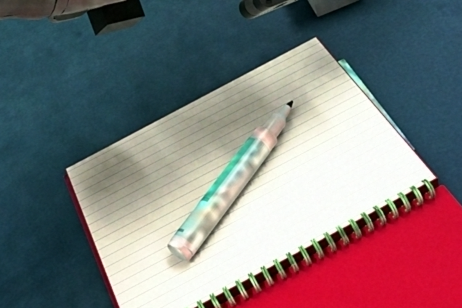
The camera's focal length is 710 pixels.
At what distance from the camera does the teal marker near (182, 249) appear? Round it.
~42 cm
